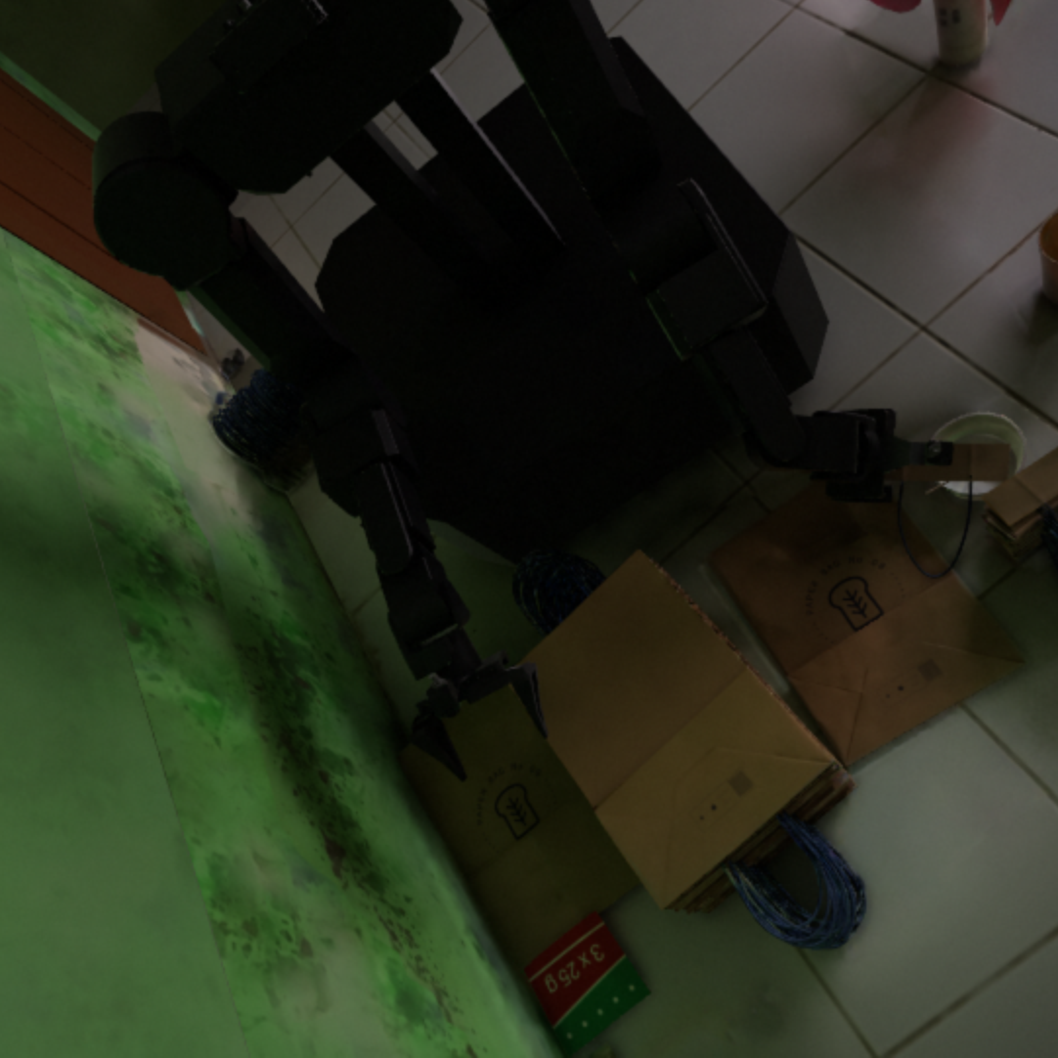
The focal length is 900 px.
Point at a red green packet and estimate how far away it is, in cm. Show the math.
Position in the image: (570, 974)
Opposite edges: (545, 1012), (623, 951)
Size in the image = sqrt((623 - 545)^2 + (1012 - 951)^2) = 99 px
Real size: about 12.5 cm
Distance from the camera = focal length * real size / size in the image = 900 * 12.5 / 99 = 113.6 cm
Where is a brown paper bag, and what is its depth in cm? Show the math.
Position in the image: (869, 595)
Opposite edges: (790, 500), (936, 713)
Size in the image = sqrt((936 - 790)^2 + (713 - 500)^2) = 258 px
Real size: about 31.6 cm
Distance from the camera = focal length * real size / size in the image = 900 * 31.6 / 258 = 110.2 cm
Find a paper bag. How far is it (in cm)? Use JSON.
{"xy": [751, 773], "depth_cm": 93.6}
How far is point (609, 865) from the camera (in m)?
1.122
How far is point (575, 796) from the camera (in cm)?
116.9
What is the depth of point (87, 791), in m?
0.783
